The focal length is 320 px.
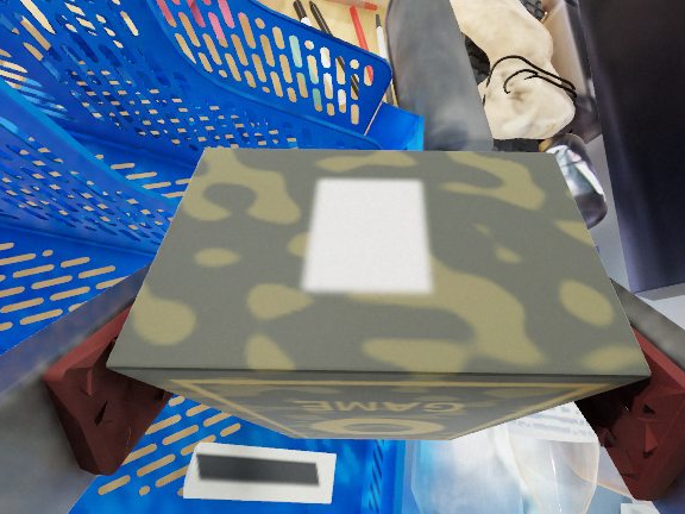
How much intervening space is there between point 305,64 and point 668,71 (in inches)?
12.57

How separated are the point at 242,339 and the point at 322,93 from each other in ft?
0.937

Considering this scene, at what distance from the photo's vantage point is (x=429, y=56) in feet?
0.989

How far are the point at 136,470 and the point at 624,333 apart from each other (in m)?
0.258

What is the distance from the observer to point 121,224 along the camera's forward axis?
0.201 m

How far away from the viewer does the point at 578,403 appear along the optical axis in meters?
0.045

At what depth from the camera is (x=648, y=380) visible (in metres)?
0.034

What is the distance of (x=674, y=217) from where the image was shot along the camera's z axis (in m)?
0.227

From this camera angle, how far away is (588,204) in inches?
11.98

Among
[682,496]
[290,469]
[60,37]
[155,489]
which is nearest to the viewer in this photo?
[682,496]

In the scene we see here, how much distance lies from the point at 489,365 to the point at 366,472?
23.9 cm

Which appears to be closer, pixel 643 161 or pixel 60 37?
pixel 60 37

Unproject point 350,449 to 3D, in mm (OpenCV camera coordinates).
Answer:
(7, 140, 236)

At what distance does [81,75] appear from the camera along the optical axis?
20.6 cm

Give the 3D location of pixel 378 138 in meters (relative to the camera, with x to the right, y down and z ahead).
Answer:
(0.039, -0.120, 0.325)

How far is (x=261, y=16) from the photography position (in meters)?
0.229

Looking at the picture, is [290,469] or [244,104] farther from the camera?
[244,104]
